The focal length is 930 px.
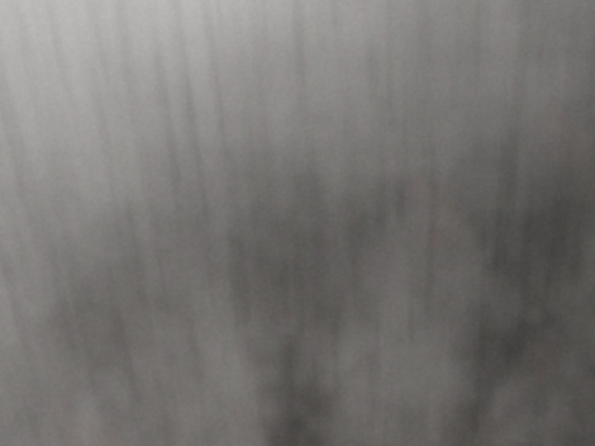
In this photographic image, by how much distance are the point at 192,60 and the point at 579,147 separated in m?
0.051

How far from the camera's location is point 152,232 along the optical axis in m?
0.128

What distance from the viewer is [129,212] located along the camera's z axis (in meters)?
0.127

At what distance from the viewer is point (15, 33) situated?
11.5 centimetres

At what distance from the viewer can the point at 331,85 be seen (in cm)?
11.7

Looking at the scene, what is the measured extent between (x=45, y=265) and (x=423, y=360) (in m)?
0.056

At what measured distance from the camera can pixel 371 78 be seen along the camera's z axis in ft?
0.384

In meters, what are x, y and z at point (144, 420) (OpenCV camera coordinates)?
(-0.024, 0.031, 0.144)

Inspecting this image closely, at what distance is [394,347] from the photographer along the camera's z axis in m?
0.137

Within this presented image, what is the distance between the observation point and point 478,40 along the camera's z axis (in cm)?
11.4

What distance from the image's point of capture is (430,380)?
14.0 cm

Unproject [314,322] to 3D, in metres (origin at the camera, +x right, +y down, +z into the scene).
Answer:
(0.003, 0.015, 0.135)

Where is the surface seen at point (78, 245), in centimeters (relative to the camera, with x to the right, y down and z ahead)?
(-3.0, 0.3, 12.9)

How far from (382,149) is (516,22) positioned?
2.3 cm

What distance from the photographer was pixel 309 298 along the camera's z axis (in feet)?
0.436

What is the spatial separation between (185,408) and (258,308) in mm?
22

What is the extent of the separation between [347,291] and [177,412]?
3.4 centimetres
